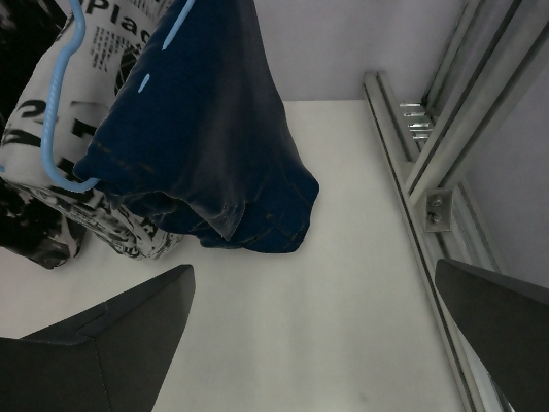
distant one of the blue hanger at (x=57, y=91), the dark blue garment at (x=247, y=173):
The dark blue garment
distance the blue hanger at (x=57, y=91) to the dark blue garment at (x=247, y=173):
8.8 inches
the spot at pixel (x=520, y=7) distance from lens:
8.7 inches
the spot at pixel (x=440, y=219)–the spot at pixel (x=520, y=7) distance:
9.0 inches
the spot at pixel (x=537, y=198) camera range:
15.5 inches
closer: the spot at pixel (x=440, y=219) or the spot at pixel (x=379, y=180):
The spot at pixel (x=440, y=219)
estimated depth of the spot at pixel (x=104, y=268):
16.3 inches
